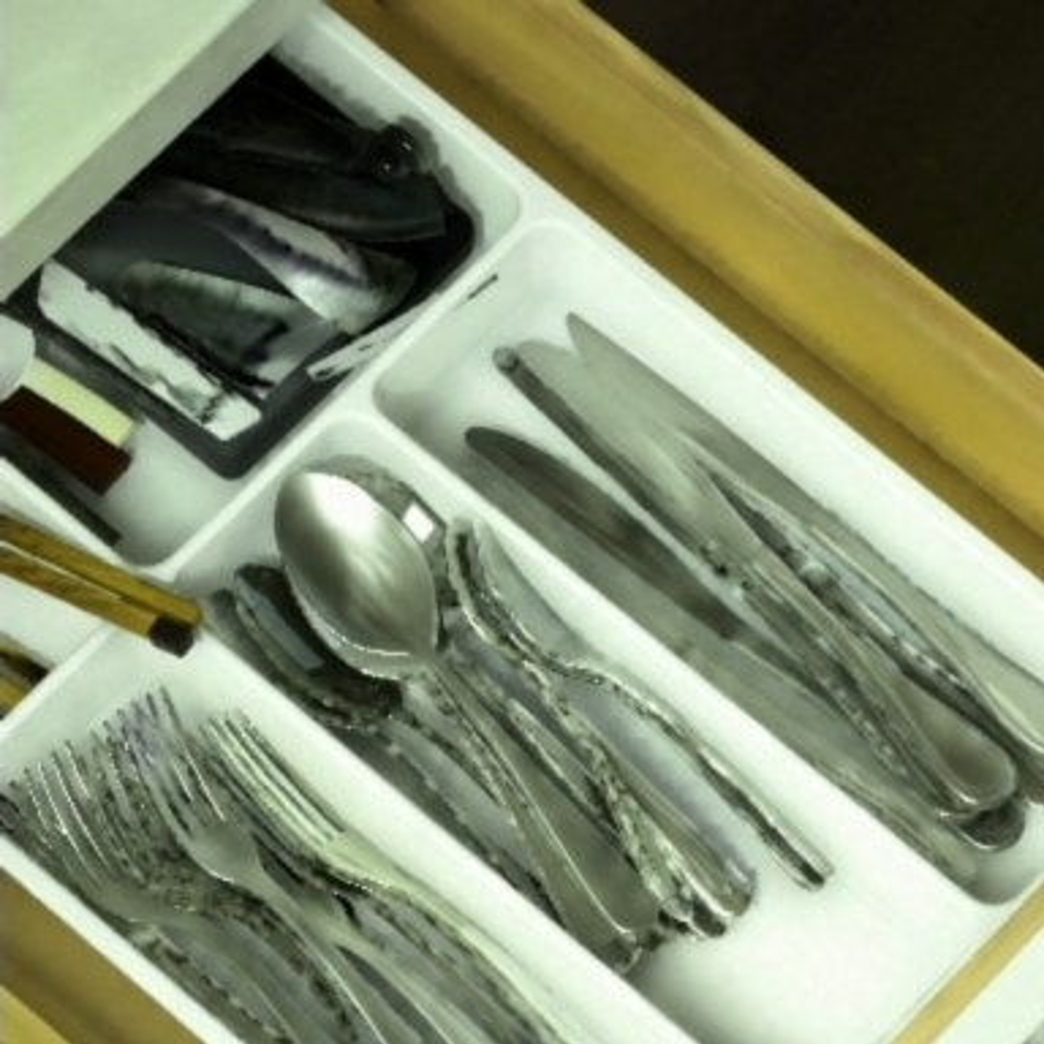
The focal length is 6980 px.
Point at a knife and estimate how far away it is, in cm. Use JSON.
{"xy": [906, 759], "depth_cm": 221.2}
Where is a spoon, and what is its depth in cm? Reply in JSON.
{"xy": [656, 857], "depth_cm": 218.5}
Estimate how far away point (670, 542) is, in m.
2.25
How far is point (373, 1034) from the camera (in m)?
2.17
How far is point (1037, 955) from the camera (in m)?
2.09
